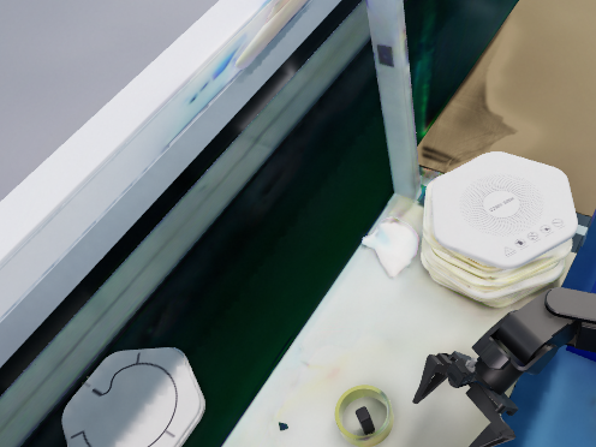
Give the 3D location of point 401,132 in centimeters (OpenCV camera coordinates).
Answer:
(18.8, -16.3, 111.5)

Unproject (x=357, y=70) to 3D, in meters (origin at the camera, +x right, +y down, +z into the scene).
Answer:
(0.151, -0.387, 1.575)

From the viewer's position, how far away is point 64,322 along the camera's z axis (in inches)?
50.16

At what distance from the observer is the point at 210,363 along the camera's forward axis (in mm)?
1134

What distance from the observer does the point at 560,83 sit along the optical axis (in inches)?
53.46

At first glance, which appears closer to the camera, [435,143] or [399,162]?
[399,162]

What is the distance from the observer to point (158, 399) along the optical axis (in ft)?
3.586

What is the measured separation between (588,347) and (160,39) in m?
0.718

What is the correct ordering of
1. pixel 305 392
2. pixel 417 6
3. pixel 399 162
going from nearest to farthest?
pixel 305 392, pixel 399 162, pixel 417 6

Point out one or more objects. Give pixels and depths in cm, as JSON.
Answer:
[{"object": "rounded octagonal slab", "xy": [475, 292], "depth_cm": 103.5}, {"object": "yellow-green tape roll", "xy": [339, 412], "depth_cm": 97.2}, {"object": "crumpled white cloth", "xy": [386, 242], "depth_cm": 116.9}, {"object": "grey frame post", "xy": [389, 34], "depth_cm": 95.9}]

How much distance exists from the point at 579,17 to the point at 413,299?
2.905ft

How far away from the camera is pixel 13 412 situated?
115.2 cm

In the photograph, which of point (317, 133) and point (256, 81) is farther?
point (317, 133)

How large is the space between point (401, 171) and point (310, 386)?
44.5cm

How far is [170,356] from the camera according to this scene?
45.02 inches

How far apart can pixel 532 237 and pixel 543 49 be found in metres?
0.634

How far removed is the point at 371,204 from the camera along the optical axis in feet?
4.212

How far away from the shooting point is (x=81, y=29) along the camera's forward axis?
93.2 cm
